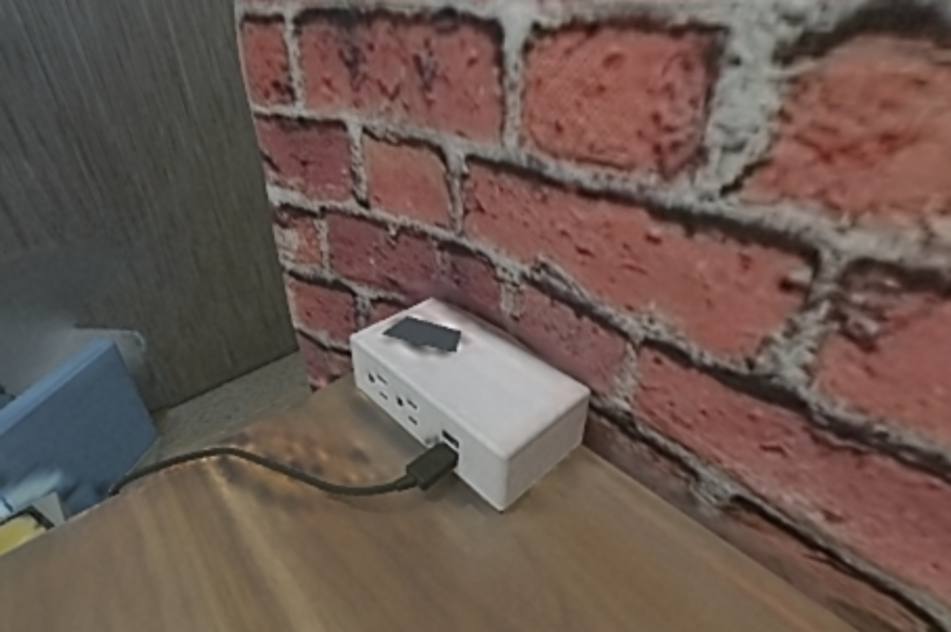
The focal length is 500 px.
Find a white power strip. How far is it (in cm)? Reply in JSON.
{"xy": [482, 384], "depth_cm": 28.5}
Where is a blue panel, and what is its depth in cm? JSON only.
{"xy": [65, 417], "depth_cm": 114.9}
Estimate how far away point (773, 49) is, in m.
0.166
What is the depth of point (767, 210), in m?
0.186
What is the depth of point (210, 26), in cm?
126.2
